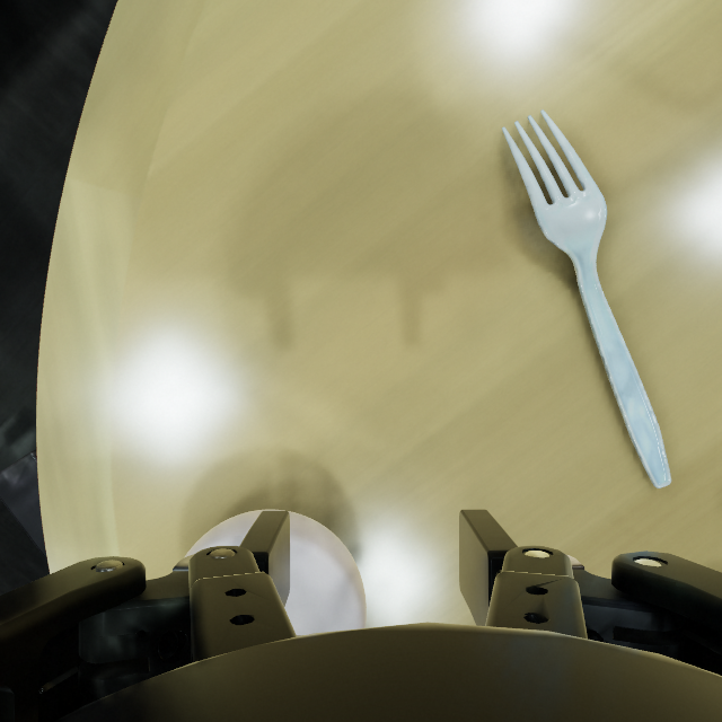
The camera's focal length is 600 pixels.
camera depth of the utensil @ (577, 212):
22.3cm
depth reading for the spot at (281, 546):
13.8cm
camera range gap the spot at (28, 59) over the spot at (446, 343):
49.9cm
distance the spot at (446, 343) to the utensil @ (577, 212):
7.0cm
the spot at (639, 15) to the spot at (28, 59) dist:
76.8cm
